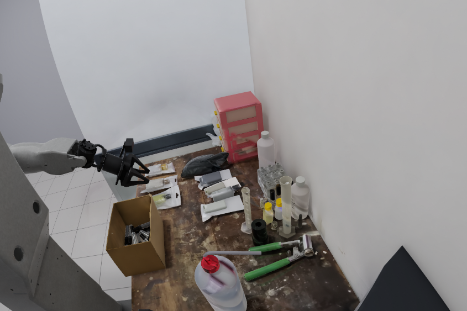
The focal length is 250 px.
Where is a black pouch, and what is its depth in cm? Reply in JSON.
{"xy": [209, 162], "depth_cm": 91.2}
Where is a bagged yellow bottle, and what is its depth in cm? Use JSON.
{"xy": [164, 202], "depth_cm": 81.0}
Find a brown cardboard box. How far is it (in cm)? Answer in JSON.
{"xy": [154, 260], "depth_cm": 58.5}
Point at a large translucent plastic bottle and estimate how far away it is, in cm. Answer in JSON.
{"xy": [231, 296], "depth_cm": 41.3}
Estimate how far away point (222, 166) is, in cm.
96.4
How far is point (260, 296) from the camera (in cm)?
53.6
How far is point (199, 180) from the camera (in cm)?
88.3
